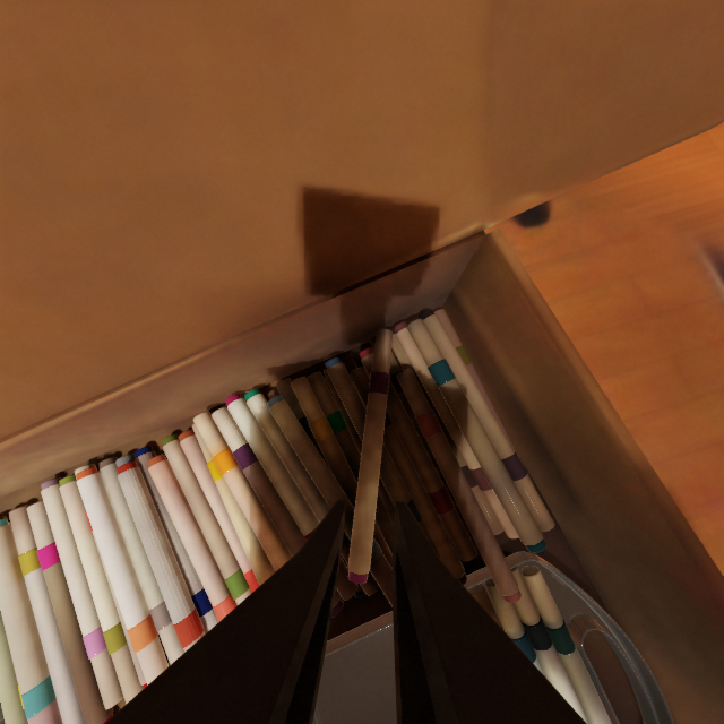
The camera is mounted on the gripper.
Input: Is the marker at pixel (365, 492) set back farther from the camera than the point at (707, 321)? Return a boolean.
Output: False
Input: For this image, is the point at (561, 489) less than 8 cm away from the camera? Return a boolean.
Output: False
Input: how far apart the point at (506, 0) and the marker at pixel (365, 492)
Answer in cm. Just the number.
Output: 16.9
Input: Which is closer: the point at (348, 511), the point at (223, 174)?
Output: point at (223, 174)
Input: Estimate the camera's range to the point at (705, 20). Answer in cm. Just the number.
Output: 6.9
